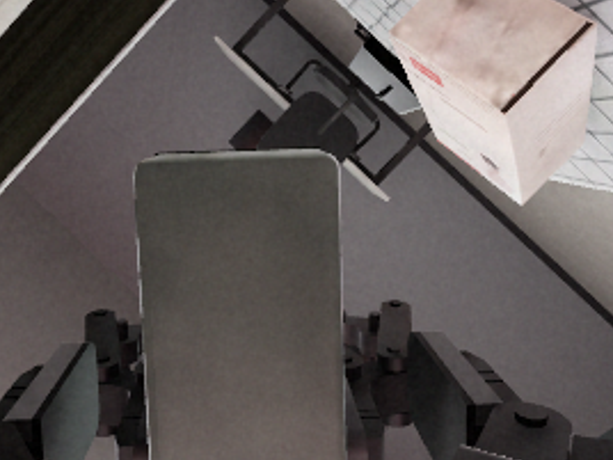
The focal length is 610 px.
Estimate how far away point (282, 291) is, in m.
0.142
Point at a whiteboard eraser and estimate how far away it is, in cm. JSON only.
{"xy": [248, 216], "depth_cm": 14.0}
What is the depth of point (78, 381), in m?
0.128
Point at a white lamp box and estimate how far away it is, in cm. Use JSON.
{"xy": [508, 46], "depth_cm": 37.5}
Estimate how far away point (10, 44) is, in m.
1.102
